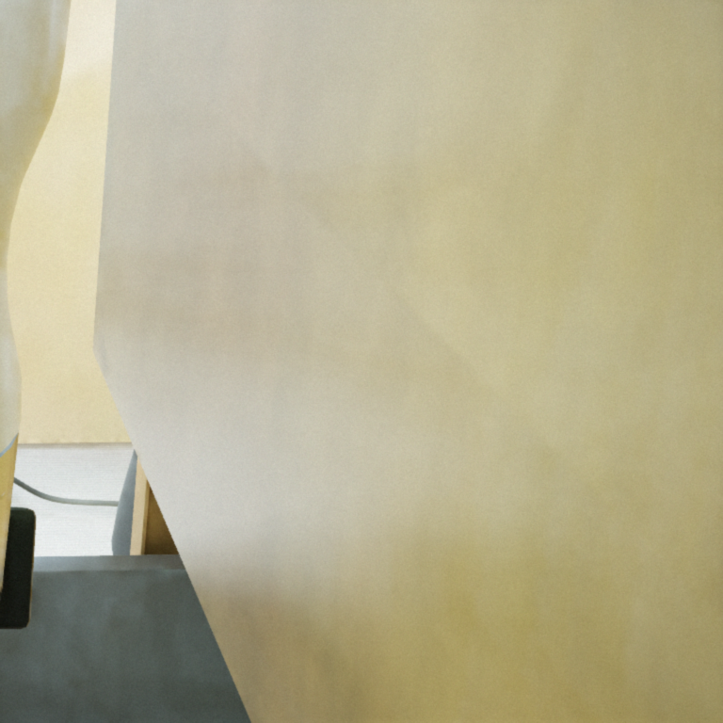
distance from camera to the spot at x=420, y=551 in meters? Tell me briefly.
=> The distance from the camera to the spot at x=420, y=551 is 0.255 m.
how far is the spot at x=474, y=28 from the spot at x=38, y=41 in real life
Report lengths in meters. Tell me briefly.
=> The distance from the spot at x=38, y=41 to the spot at x=474, y=28 is 0.062 m.
Is the spot at x=295, y=337 less than 0.7 m out from the lens? True or false?
=> True
Give me the range from the camera to the spot at x=75, y=183. Report lengths in meters. Tell me briefly.
=> The spot at x=75, y=183 sits 1.786 m from the camera.
